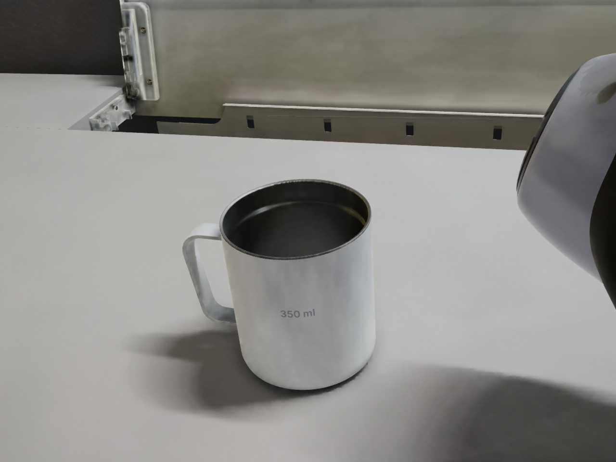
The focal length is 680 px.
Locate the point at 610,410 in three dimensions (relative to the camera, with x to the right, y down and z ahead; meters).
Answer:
(0.162, 0.096, 0.362)

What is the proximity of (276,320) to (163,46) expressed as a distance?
1.906 feet

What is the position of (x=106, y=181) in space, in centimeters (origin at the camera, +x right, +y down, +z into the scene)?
(-19.1, -4.7, 64.1)

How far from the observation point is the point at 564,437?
0.350 meters

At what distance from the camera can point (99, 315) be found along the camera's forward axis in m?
0.467

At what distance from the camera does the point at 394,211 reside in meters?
0.553

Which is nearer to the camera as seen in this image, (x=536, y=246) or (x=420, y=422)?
(x=420, y=422)

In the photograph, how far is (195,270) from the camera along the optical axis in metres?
0.412

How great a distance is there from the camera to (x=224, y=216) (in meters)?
0.380

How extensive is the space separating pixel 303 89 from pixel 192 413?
1.685 feet

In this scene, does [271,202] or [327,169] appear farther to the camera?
[327,169]

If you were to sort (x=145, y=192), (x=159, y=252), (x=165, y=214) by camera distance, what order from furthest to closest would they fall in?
(x=145, y=192)
(x=165, y=214)
(x=159, y=252)

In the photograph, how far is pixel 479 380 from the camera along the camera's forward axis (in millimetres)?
388

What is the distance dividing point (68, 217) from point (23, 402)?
0.221 m

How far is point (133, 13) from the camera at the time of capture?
32.78 inches

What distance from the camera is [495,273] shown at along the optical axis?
1.548 ft

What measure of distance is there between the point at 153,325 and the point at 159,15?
0.507 metres
